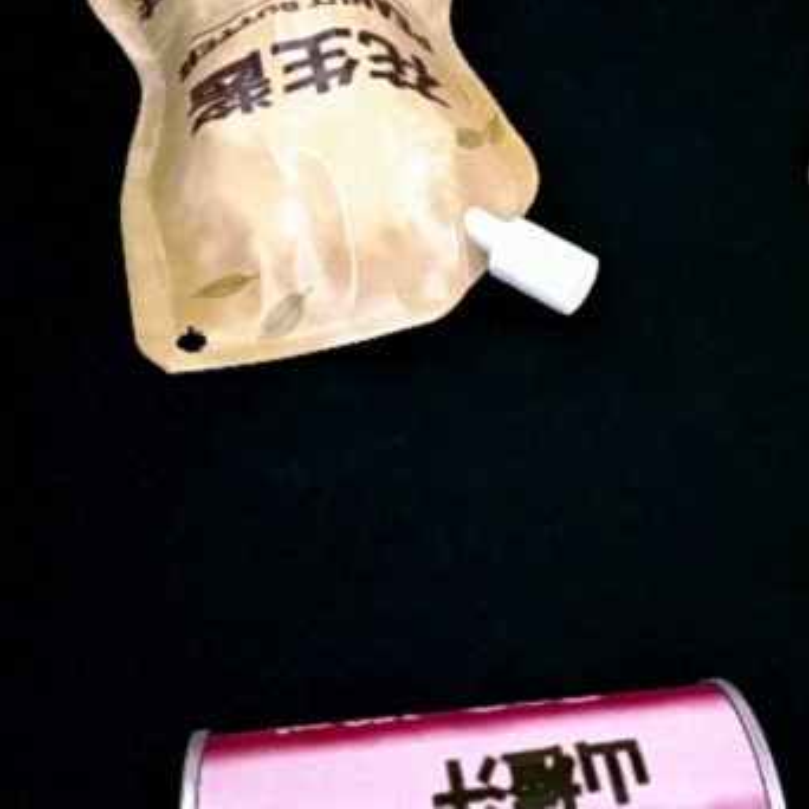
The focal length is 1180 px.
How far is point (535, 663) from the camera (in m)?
0.243
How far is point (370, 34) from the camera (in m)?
0.313
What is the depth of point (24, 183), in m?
0.297
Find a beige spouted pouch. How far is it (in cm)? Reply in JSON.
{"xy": [282, 228], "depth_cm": 28.5}
